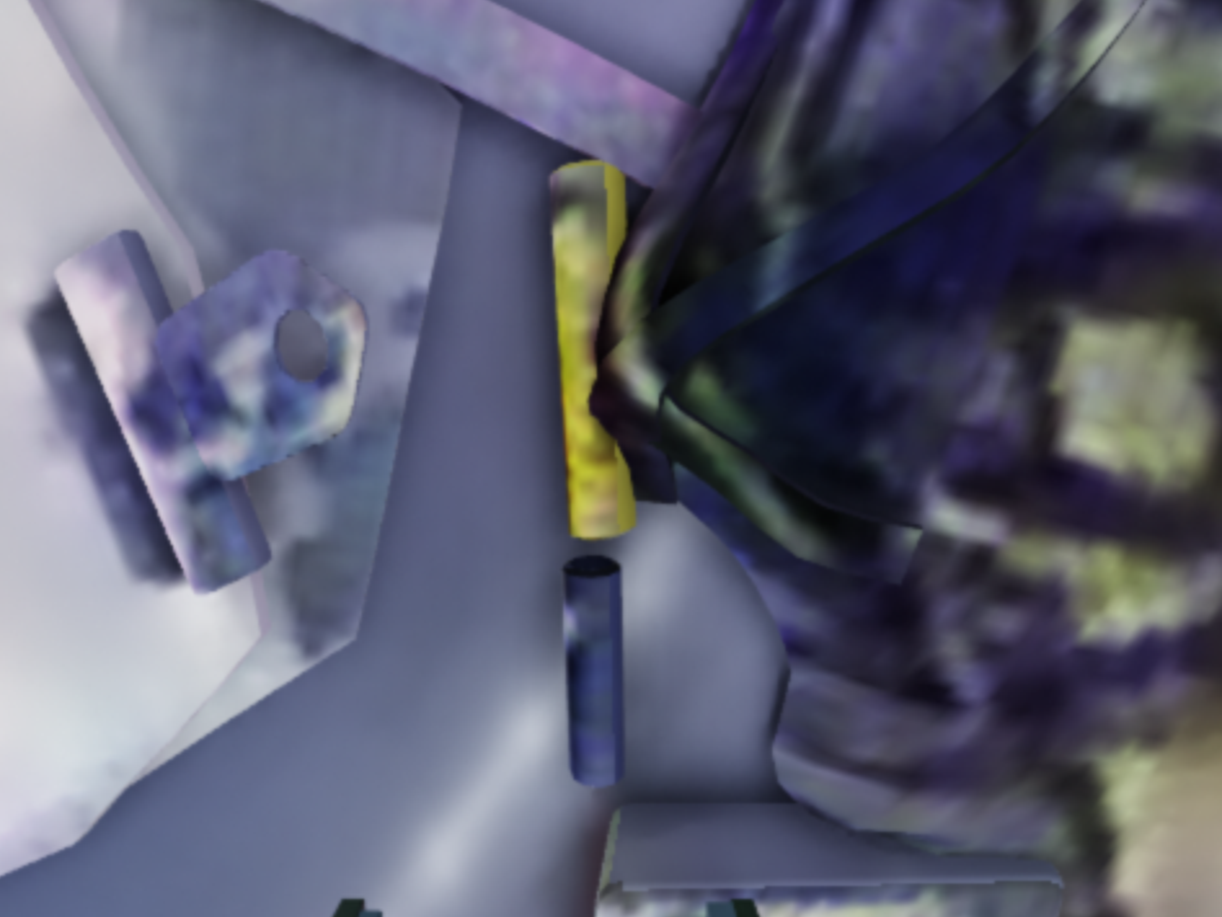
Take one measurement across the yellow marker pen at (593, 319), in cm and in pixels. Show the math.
Physical size ≈ 7.0 cm
Edge pixels: (586, 160), (604, 539)
Size in the image = √((604 − 586)² + (539 − 160)²) = 379 px
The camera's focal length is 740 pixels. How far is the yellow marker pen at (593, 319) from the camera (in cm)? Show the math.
Depth = focal length × physical size ÷ size in the image = 740 × 7.0 ÷ 379 = 13.7 cm
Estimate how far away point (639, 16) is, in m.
0.136
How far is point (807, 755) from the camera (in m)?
0.155
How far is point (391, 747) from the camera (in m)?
0.166
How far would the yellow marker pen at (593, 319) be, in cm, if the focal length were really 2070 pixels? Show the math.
Depth = focal length × physical size ÷ size in the image = 2070 × 7.0 ÷ 379 = 38.2 cm
